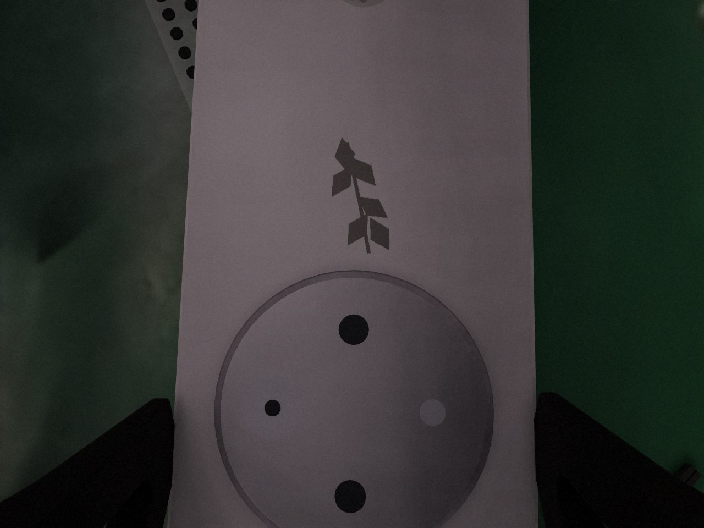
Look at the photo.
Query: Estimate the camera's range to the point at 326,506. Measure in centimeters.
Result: 10.8 cm
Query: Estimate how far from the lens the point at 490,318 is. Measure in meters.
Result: 0.112 m
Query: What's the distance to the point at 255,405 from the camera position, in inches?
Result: 4.4 in
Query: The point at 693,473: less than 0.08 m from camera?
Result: No
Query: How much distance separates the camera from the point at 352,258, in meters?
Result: 0.115 m
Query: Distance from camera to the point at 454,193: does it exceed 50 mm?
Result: Yes
